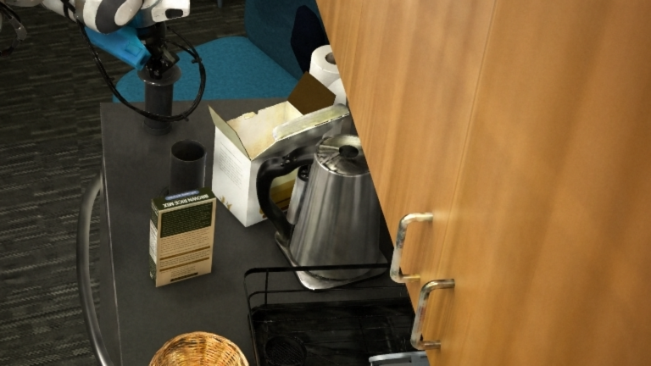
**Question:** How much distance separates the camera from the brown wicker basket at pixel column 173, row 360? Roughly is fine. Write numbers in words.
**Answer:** two hundred eighteen centimetres

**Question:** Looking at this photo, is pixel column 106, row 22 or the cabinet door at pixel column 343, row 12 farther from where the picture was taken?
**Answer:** pixel column 106, row 22

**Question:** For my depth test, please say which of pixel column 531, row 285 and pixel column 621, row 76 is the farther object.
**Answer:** pixel column 531, row 285

